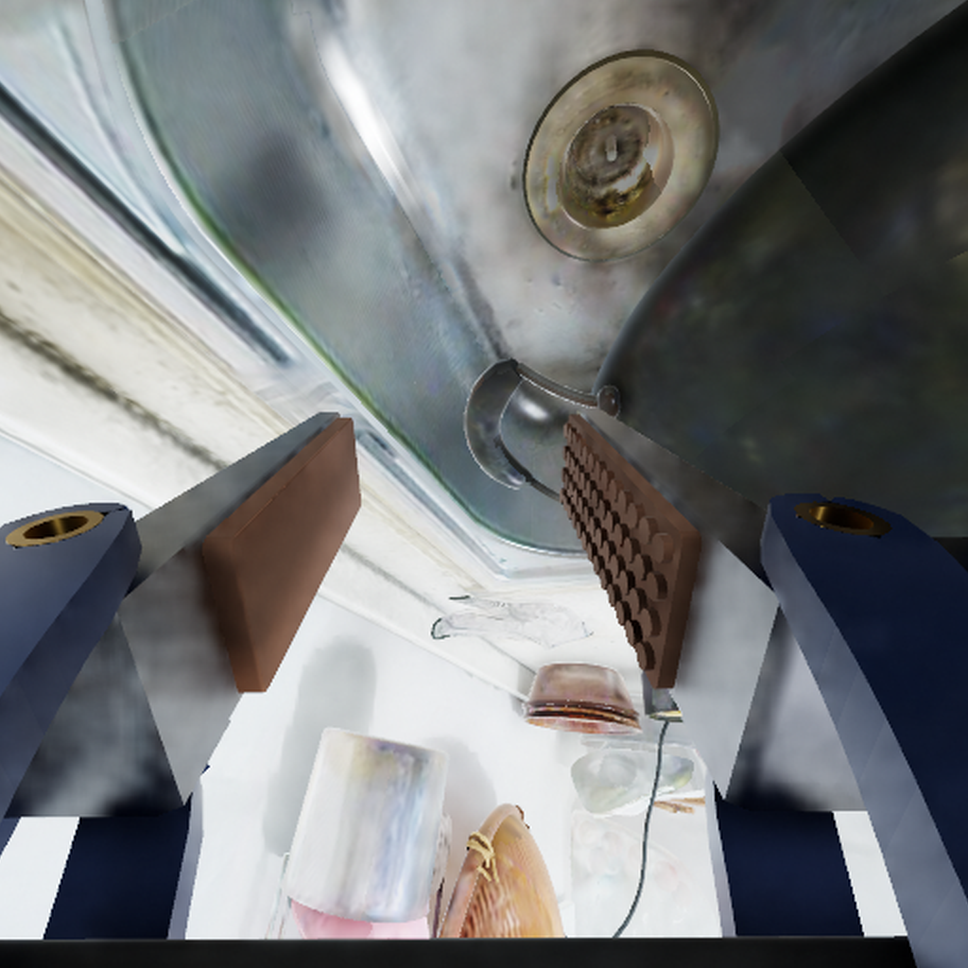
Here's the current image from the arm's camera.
TCP centering move for the metal utensil holder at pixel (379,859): Left: 4.8 centimetres, then down: 27.0 centimetres
sideways move to the spot at pixel (305,774): Left: 11.5 centimetres
lateral correction for the drain strainer: Right
the metal utensil holder distance from viewpoint: 26.6 centimetres
the drain strainer height off gripper centerline, wrist view: Up: 11.8 centimetres
